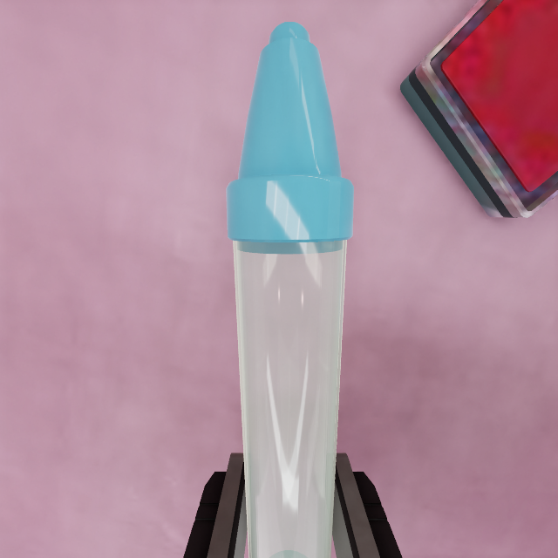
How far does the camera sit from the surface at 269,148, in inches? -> 1.9
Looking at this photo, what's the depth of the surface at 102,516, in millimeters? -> 164
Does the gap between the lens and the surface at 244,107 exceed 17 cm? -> no
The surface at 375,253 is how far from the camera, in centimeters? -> 12.5
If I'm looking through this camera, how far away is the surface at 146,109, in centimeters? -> 11.1
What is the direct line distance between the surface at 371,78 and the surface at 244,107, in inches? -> 2.2
